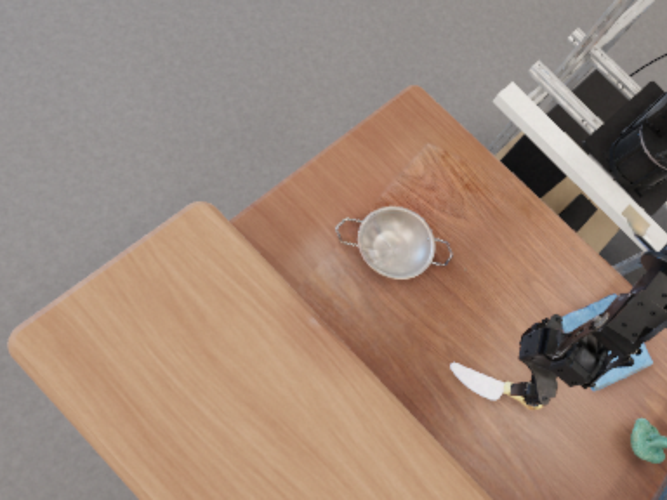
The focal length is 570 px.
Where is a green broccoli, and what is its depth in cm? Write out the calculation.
Position in the image: (643, 447)
Endpoints: (632, 431), (665, 454)
Span in the image = sqrt((665 - 632)**2 + (454 - 431)**2) = 40 px
True span ~ 5.2 cm
Distance from the camera = focal length * true span / span in the image = 570 * 5.2 / 40 = 74.1 cm
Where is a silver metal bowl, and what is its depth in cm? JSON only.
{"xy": [409, 240], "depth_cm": 74.6}
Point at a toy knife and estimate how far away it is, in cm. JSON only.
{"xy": [485, 389], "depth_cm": 69.9}
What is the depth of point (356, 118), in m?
1.518
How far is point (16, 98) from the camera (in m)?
1.303
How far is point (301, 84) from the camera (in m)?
1.512
